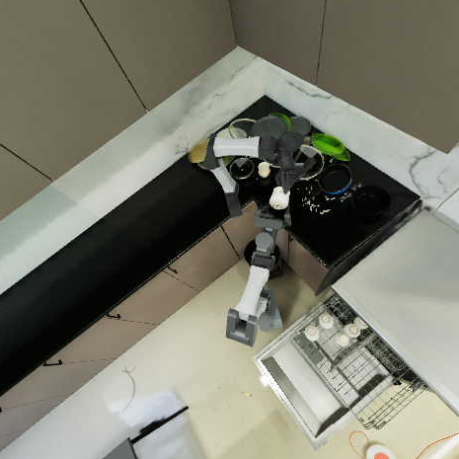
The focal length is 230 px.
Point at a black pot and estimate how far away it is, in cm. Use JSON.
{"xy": [363, 206], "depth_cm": 116.2}
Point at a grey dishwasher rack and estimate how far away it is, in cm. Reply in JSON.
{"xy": [348, 352], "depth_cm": 124.9}
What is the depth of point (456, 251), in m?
1.002
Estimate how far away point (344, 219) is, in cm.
116.4
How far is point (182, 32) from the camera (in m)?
0.799
